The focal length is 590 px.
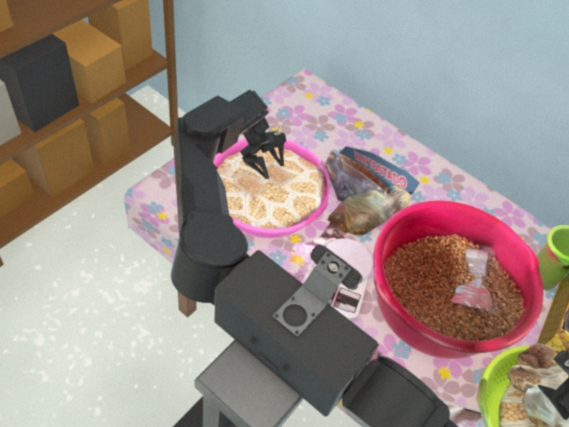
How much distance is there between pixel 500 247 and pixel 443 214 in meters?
0.172

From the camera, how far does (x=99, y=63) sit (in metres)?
2.288

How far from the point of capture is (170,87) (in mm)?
2693

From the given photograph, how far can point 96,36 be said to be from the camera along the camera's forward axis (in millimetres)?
2344

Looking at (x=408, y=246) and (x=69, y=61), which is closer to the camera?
(x=408, y=246)

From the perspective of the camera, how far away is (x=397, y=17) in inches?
75.96

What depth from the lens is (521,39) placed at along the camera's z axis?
5.559ft

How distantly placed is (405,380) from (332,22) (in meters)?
1.538

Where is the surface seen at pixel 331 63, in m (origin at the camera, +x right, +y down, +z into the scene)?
(0.177, -0.566, 2.246)

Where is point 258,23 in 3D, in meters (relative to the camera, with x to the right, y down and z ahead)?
(-0.103, -0.764, 2.381)

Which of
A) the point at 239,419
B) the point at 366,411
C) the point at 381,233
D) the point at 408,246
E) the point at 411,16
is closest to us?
the point at 366,411

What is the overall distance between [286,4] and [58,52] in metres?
0.847

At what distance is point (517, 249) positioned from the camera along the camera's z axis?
1518 mm

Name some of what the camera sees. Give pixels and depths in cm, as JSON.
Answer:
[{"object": "large pink bowl", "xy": [501, 245], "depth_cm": 156.2}, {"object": "pink plastic container", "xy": [297, 150], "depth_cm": 175.1}, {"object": "crumpled plastic bag", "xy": [357, 211], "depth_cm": 168.8}]

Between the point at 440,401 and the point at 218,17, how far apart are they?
203.1cm

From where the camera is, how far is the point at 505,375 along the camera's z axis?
1463 mm

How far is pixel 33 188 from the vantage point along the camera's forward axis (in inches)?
103.08

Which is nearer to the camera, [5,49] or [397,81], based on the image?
[5,49]
